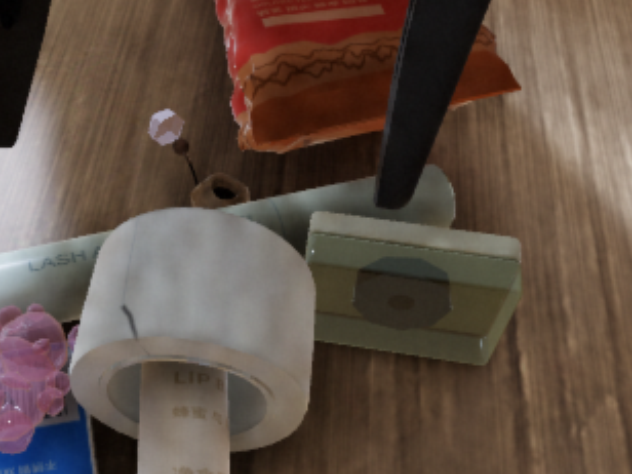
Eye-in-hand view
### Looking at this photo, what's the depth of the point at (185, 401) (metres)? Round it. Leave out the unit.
0.14

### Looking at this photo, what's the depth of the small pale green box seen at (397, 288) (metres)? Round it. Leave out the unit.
0.15

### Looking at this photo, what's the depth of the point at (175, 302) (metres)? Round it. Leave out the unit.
0.13

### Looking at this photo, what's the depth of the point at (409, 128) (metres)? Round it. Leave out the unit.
0.09

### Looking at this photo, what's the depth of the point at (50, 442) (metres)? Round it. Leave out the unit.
0.14

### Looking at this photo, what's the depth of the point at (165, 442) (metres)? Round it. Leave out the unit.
0.13

